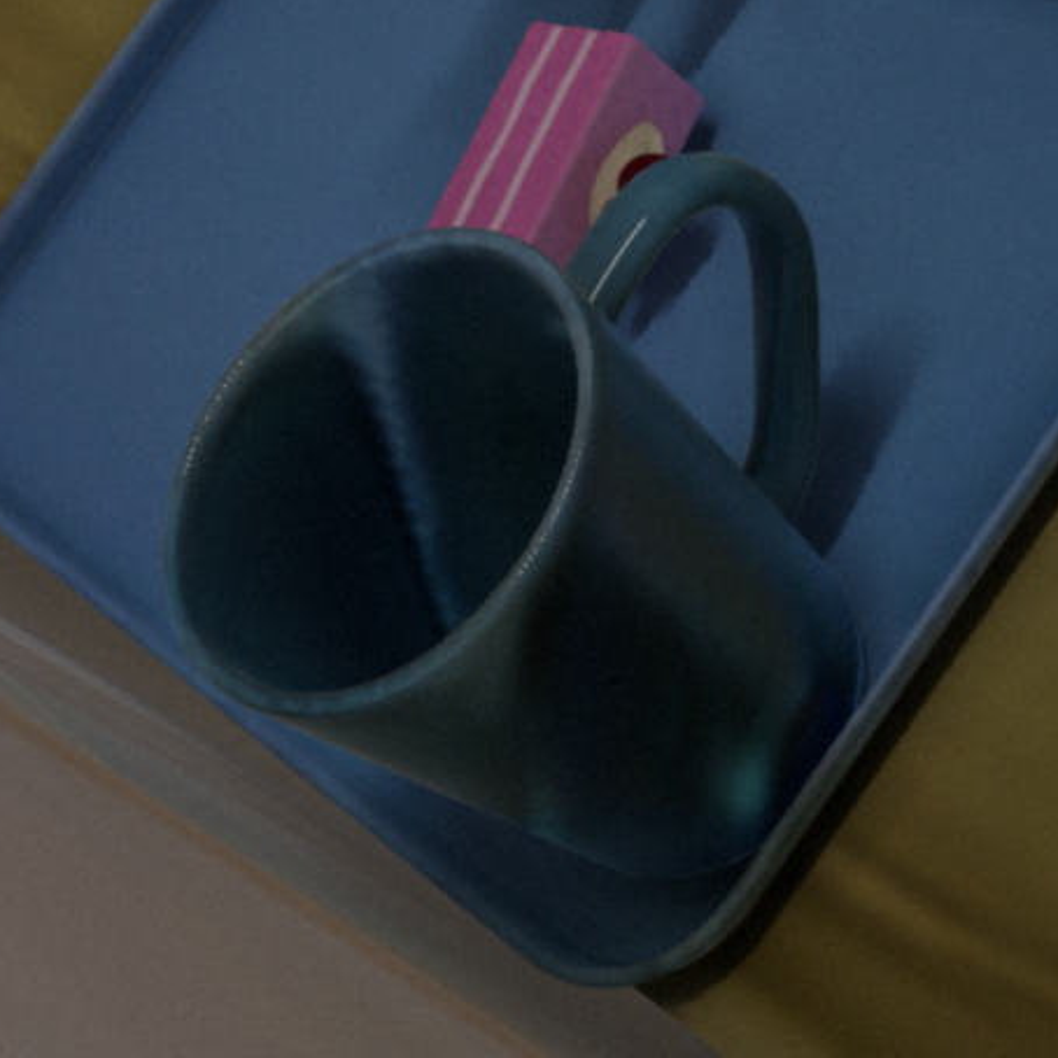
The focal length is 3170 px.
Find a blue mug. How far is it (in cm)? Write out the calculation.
Position in the image: (418, 590)
Edge pixels: (467, 226), (537, 836)
Size in pixels = sqrt((537 - 467)**2 + (836 - 226)**2) = 614 px
Real size ~ 10.2 cm
Distance = focal length * real size / size in pixels = 3170 * 10.2 / 614 = 52.7 cm
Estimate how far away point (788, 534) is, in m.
0.540
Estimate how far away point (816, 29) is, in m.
0.635
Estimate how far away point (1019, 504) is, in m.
0.545
